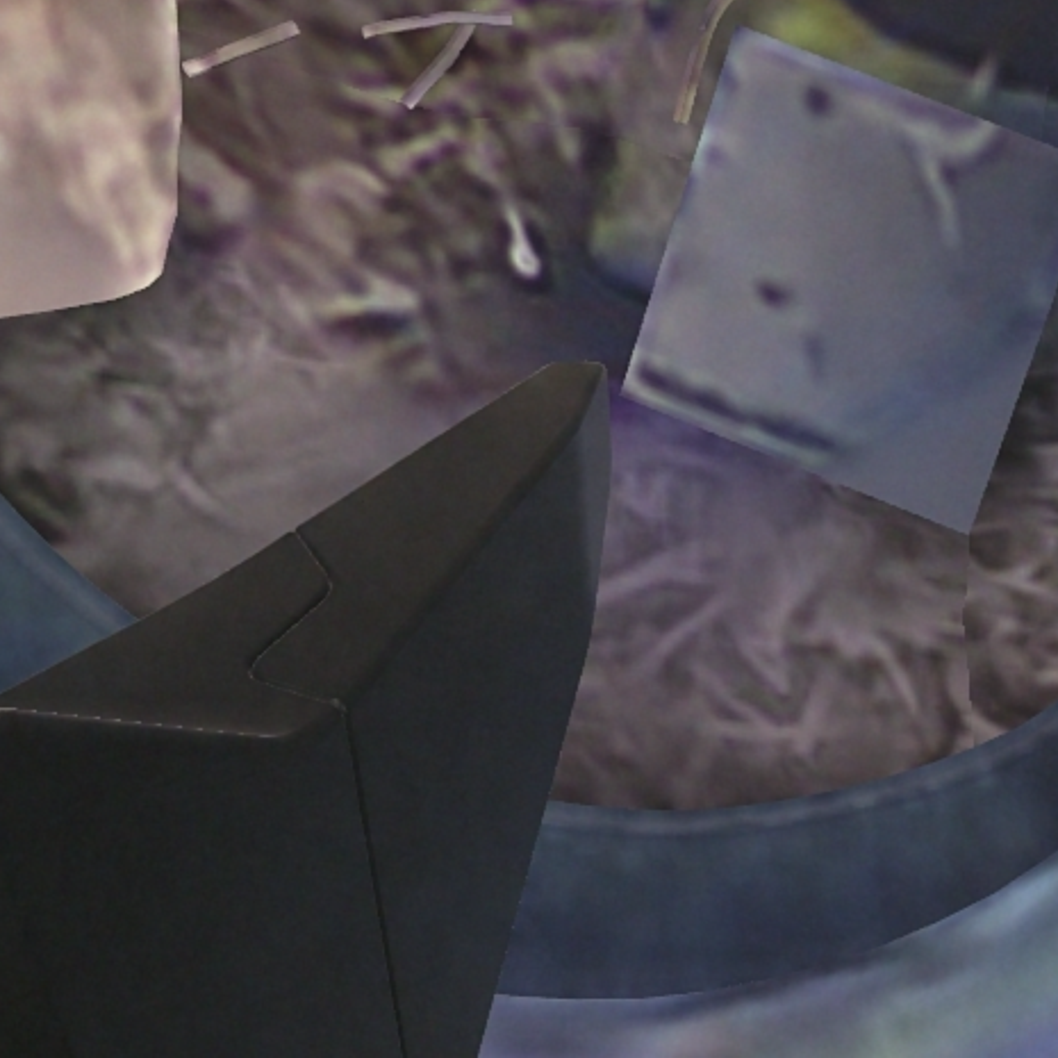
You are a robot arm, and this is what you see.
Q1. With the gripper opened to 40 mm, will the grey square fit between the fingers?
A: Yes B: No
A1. B

